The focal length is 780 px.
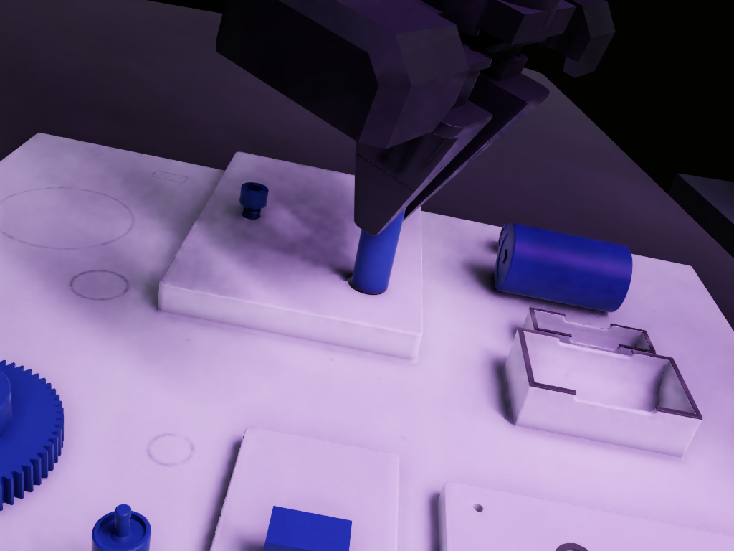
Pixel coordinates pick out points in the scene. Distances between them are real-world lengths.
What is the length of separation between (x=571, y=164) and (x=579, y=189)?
0.169 ft

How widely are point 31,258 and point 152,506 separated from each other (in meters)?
0.147

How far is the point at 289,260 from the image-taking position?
1.115ft

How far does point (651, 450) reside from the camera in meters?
0.294

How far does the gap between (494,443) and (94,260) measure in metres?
0.185

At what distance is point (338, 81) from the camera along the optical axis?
197 mm

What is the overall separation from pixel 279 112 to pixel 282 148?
69 mm

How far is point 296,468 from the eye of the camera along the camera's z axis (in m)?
0.240

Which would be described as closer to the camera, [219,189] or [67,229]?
[67,229]

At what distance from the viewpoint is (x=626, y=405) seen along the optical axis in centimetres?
31.6

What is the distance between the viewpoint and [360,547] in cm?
21.9

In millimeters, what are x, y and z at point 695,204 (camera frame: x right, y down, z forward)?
(255, -55, 605)

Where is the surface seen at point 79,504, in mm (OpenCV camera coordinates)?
(-82, 66, 223)

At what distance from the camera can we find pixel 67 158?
1.367 feet

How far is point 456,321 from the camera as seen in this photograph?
1.151ft

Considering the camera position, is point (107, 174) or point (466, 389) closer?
point (466, 389)

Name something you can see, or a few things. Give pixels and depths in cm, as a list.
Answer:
- small blue bolt (252, 193): 35.8 cm
- blue large cylinder (530, 248): 36.4 cm

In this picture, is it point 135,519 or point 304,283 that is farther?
point 304,283
